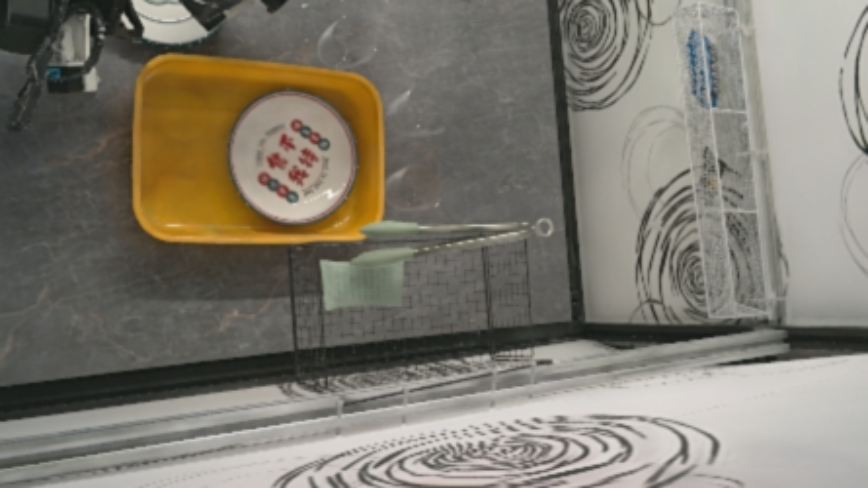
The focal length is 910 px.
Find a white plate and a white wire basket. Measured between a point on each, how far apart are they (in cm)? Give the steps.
White plate: at (274, 168), depth: about 131.5 cm
White wire basket: at (707, 14), depth: about 136.9 cm
Gap in the image plane: about 68.1 cm
Depth gap = 136.9 - 131.5 = 5.4 cm
Distance = sqrt(gap in the image plane^2 + depth gap^2) = sqrt(68.1^2 + 5.4^2) = 68.3 cm
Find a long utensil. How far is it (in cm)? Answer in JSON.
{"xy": [373, 260], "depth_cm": 100.5}
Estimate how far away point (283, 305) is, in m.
1.304
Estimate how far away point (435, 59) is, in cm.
150.4
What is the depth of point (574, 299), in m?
1.631
